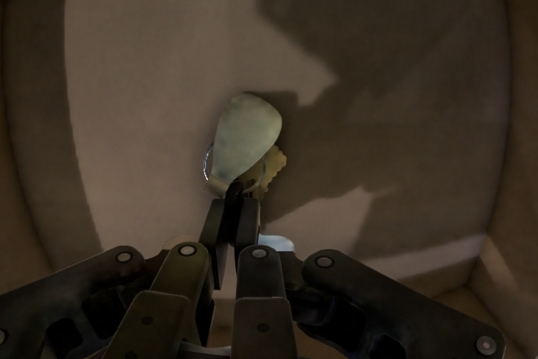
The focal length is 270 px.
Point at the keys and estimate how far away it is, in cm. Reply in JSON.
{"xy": [236, 143], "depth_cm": 10.8}
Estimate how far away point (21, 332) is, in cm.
3.1
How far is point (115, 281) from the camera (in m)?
0.06
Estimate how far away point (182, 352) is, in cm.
4.0
